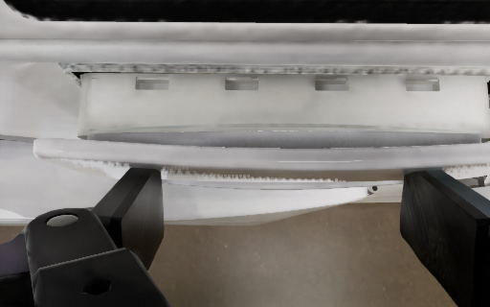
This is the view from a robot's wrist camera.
(1) Give the lateral move that would center the gripper on the spot at pixel (199, 209).
A) left 35mm B) right 35mm
Solution: A
(2) Robot self-check: advance 50mm in gripper direction; still short of the spot at pixel (22, 210)?
A) No B) Yes
Solution: B
(3) Give me the in-plane correction for aiming the gripper at the spot at pixel (262, 204).
A) left 0mm / down 46mm B) left 0mm / up 46mm
Solution: A
